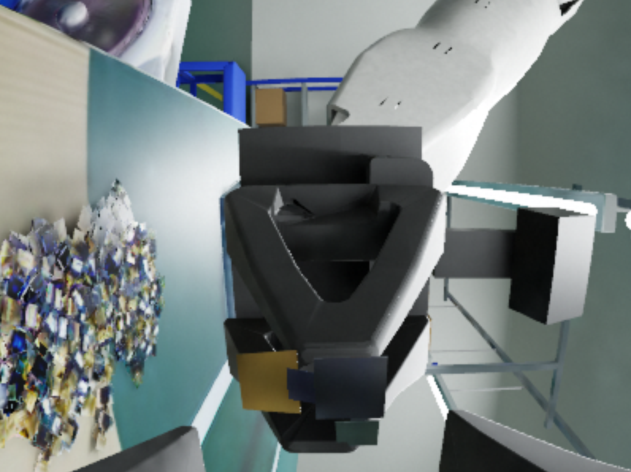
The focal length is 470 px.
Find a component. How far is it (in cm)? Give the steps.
Pixel: (270, 377)
Endpoints: (241, 392), (385, 402)
Size in the image = √((385 − 241)² + (402 − 392)²) = 144 px
True size ≈ 2.6 cm
Distance from the camera = focal length × true size ÷ size in the image = 470 × 2.6 ÷ 144 = 8.5 cm
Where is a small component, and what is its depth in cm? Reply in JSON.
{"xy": [19, 312], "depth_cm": 19.1}
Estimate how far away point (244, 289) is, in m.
0.153
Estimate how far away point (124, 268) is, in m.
0.327
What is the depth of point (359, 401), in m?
0.082
